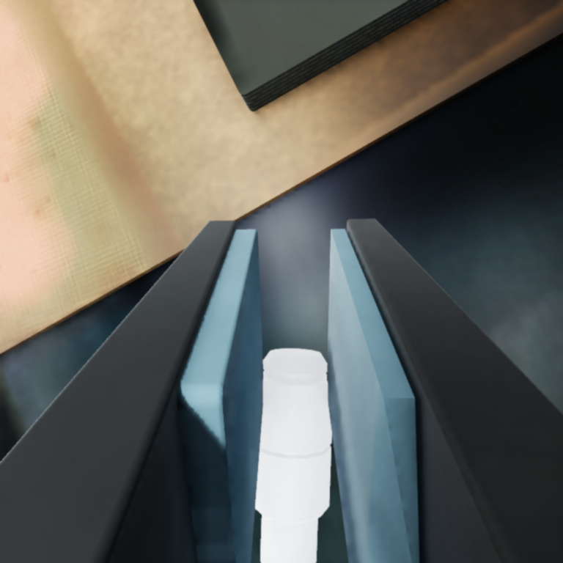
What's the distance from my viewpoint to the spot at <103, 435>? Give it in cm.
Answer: around 2.4 centimetres
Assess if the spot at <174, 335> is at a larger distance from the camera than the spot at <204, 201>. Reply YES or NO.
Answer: NO
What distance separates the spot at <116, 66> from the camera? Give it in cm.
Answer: around 13.4 centimetres
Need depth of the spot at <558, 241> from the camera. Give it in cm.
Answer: around 11.0 centimetres
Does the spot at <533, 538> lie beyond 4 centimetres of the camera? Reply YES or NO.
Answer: NO
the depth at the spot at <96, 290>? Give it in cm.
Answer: around 13.0 centimetres
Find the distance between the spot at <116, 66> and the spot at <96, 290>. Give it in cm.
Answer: around 6.7 centimetres
